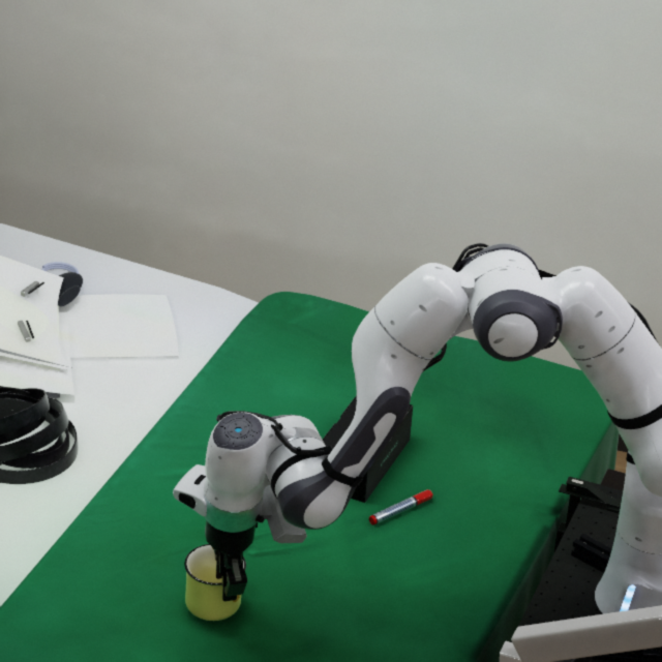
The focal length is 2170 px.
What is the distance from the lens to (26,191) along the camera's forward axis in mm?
5001

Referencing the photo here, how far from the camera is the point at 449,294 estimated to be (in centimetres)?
301.1

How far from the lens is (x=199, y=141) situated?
4.815 m

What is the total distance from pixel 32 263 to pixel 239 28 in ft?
2.474

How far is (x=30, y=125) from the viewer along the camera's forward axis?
192.84 inches

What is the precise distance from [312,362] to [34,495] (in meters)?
0.616

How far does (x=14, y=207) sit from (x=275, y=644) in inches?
77.32

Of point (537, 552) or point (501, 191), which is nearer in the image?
point (537, 552)

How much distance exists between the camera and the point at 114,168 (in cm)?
490.7

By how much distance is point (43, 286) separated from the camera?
4103 millimetres

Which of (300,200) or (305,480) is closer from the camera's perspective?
(305,480)

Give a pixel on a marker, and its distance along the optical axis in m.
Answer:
[401, 506], 3.623 m

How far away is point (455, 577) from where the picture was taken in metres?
3.502

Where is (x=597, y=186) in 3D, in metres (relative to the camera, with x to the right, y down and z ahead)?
(0.569, -0.308, 4.640)

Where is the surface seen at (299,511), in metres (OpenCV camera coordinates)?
(-0.045, 0.256, 3.080)

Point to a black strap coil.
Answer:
(26,402)

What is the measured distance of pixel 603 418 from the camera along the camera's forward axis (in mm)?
3890

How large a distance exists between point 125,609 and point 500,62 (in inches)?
65.27

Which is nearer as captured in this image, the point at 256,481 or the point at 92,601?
the point at 256,481
